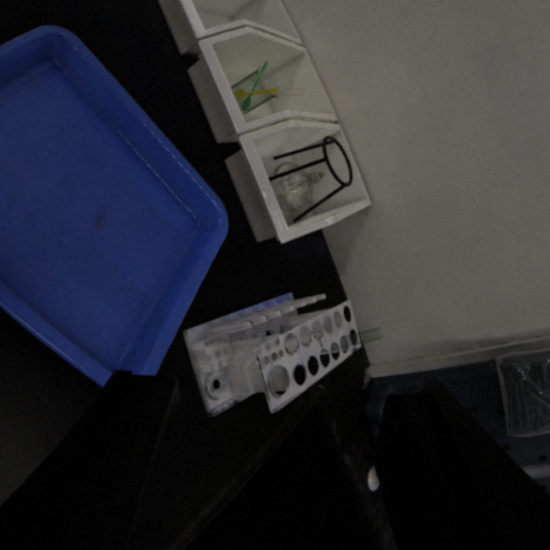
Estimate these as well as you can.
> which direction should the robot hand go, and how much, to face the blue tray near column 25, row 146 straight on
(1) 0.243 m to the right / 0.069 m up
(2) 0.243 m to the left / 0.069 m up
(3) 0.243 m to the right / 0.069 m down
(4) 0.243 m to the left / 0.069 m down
2
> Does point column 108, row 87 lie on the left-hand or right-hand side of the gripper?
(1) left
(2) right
1
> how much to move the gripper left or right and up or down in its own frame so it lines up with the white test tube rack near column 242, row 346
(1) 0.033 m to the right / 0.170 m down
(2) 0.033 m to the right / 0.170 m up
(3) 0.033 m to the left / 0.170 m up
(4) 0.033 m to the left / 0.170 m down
4
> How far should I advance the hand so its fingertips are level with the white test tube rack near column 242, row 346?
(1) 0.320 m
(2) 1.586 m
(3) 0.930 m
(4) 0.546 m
1
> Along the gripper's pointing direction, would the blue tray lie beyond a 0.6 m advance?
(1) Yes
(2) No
2
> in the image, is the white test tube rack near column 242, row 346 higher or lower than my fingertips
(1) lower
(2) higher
2
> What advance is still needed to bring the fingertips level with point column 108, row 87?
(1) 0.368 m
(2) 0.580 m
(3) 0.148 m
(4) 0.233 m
1
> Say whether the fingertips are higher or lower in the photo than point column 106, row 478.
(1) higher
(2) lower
1
